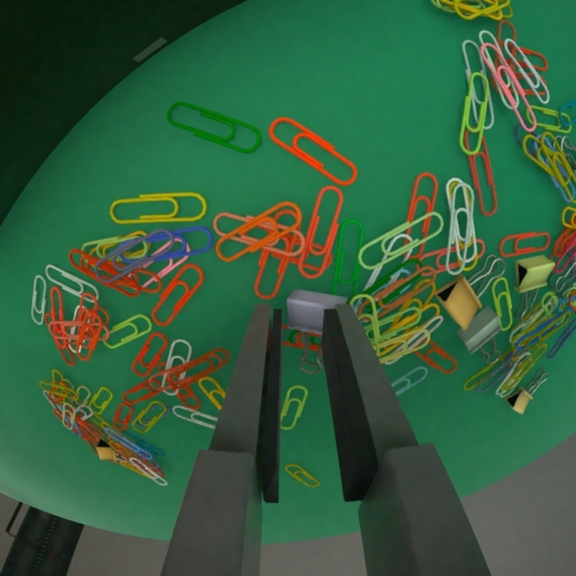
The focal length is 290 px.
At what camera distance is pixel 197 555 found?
1.8 centimetres

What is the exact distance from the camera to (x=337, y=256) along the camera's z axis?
0.084 m

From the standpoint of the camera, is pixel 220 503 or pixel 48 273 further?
pixel 48 273

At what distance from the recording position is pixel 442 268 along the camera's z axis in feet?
0.282

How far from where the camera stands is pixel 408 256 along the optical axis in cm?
8.2

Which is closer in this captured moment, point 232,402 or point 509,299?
point 232,402

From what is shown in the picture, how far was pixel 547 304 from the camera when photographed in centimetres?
8.8

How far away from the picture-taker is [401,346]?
0.095 meters

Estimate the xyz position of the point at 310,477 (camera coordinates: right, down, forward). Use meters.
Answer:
(0.013, 0.107, 0.139)

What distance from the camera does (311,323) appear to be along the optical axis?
8.7 cm

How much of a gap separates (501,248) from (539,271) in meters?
0.020

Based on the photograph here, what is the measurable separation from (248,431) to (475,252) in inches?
3.30

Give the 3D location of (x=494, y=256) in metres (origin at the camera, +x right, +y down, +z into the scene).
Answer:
(0.073, -0.011, 0.084)

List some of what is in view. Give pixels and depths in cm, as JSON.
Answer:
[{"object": "red paper clip", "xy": [169, 289], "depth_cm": 8.9}, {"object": "yellow binder clip", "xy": [531, 270], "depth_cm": 7.8}, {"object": "red-orange paper clip", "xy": [121, 290], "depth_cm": 8.5}, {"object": "purple paper clip", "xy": [135, 265], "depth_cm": 8.0}, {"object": "lavender binder clip", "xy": [310, 320], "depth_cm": 8.6}]

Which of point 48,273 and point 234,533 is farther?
point 48,273

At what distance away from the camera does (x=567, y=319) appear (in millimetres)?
83

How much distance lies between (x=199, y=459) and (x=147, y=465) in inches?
5.71

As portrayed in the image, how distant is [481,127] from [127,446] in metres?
0.209
